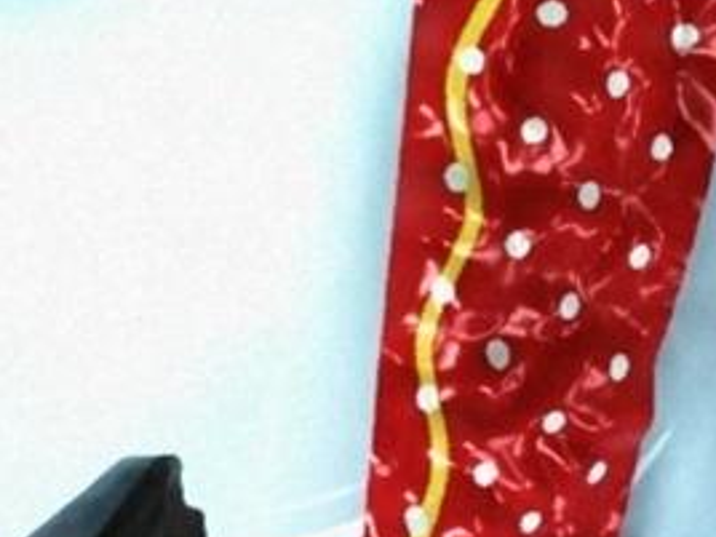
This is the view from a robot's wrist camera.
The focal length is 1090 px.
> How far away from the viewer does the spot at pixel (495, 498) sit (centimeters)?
13.6 cm
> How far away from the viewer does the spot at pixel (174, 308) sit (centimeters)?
14.9 cm
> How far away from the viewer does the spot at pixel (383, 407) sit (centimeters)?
13.9 cm
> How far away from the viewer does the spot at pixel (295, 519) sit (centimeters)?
16.2 cm
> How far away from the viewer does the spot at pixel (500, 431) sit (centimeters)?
13.4 cm
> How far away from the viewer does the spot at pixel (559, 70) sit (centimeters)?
12.4 cm
